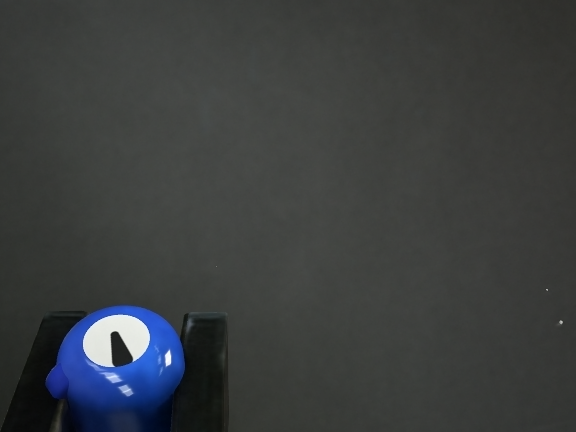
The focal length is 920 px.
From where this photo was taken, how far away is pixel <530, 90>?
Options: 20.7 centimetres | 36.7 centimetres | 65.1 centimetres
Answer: 36.7 centimetres
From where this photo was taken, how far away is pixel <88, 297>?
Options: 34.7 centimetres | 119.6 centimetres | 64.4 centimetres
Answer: 34.7 centimetres
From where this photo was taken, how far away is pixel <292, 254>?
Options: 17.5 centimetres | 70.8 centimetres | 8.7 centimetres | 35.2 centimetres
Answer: 35.2 centimetres
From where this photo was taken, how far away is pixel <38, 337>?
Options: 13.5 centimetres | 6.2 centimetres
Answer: 13.5 centimetres
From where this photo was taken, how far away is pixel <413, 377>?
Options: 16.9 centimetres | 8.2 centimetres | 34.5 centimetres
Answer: 34.5 centimetres
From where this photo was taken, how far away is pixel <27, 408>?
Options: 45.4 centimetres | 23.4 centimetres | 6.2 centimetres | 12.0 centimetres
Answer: 12.0 centimetres
